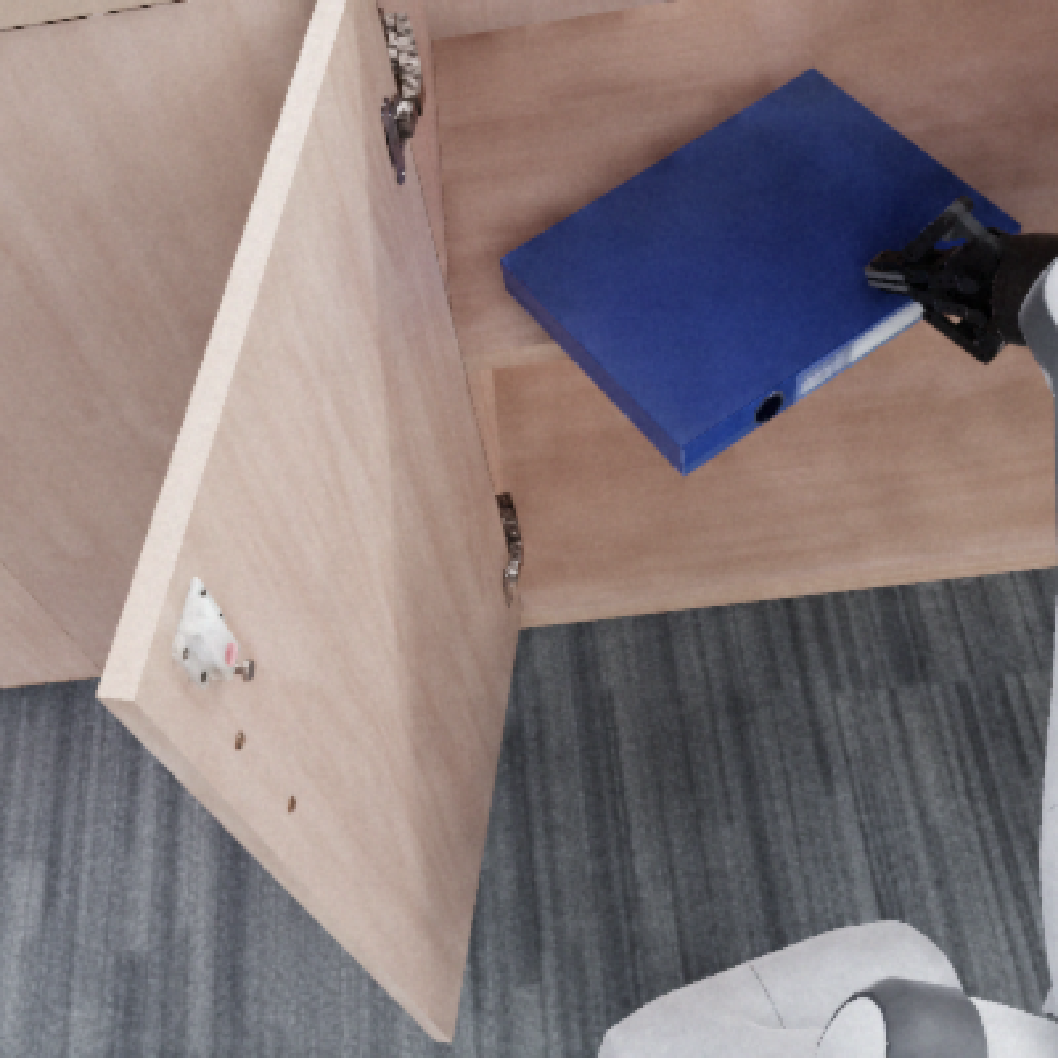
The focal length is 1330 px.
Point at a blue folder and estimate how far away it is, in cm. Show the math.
Pixel: (718, 252)
Edges: (584, 372), (921, 150)
Span in the image = sqrt((921 - 584)^2 + (372 - 150)^2) = 404 px
Real span ≈ 32.7 cm
Depth = focal length * real span / span in the image = 1330 * 32.7 / 404 = 107.7 cm
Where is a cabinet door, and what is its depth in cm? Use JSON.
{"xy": [331, 678], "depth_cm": 77.0}
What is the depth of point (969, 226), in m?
0.88
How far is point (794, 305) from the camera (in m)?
0.99
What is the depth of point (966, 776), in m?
1.32
